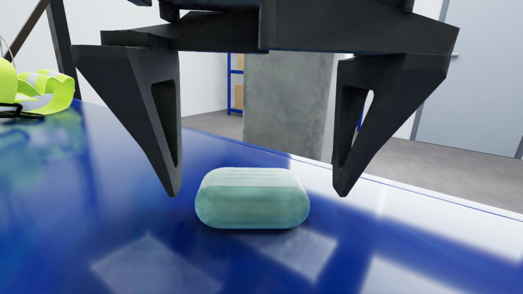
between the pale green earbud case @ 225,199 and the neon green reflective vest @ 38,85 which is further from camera neon green reflective vest
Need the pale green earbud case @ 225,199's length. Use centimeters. 5.7
